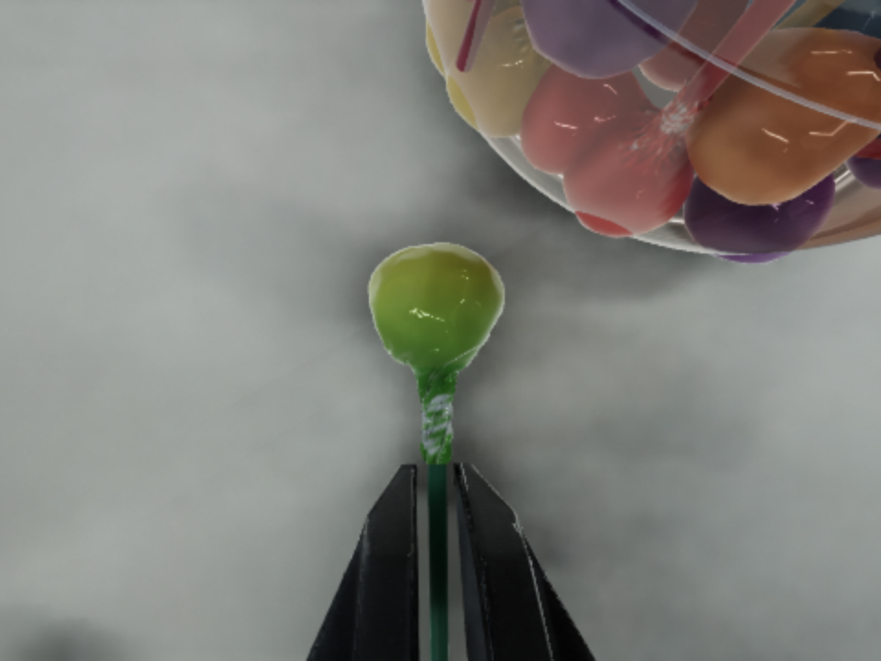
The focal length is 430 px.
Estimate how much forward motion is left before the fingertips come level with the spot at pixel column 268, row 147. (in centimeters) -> ~5.5 centimeters
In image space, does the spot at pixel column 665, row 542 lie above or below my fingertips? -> below
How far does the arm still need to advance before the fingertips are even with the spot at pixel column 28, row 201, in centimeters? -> ~4.5 centimeters
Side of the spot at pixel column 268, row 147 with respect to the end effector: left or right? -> left
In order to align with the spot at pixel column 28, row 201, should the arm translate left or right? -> left
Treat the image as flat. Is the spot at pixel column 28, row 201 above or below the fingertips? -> above
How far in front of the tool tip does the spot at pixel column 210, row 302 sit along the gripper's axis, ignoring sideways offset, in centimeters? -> ~2.9 centimeters
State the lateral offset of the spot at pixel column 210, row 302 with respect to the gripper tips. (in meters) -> 0.054 meters left
